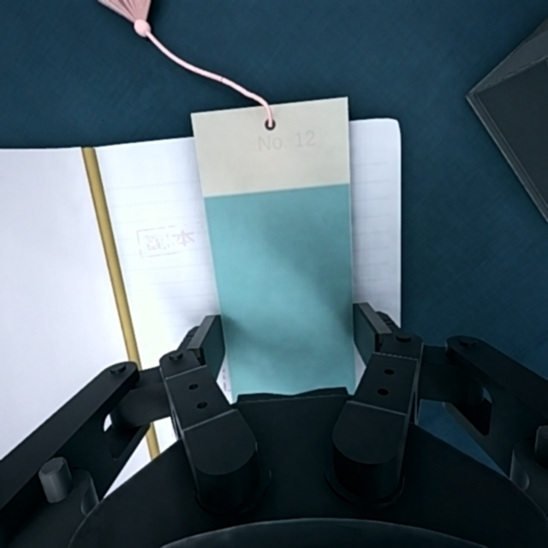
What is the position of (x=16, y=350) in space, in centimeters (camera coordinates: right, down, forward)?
(-11.9, 3.5, 14.3)

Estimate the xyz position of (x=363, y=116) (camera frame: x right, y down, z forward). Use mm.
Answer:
(41, -73, 143)

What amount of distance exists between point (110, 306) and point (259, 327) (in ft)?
0.251

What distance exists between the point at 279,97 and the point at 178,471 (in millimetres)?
145

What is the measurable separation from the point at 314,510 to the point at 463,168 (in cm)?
15.7

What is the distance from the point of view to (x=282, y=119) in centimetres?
13.1

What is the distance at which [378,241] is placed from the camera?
0.497 ft

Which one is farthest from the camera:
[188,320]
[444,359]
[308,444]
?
[188,320]

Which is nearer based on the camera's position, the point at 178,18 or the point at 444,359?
the point at 444,359

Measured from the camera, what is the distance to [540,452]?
6.5 centimetres

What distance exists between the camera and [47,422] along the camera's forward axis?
3.22 inches

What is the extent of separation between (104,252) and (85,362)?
2.28 inches

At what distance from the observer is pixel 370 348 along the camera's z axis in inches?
4.87

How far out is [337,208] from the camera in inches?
5.50

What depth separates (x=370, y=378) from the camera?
79 mm

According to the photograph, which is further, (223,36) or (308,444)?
(223,36)

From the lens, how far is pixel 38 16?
5.24 inches
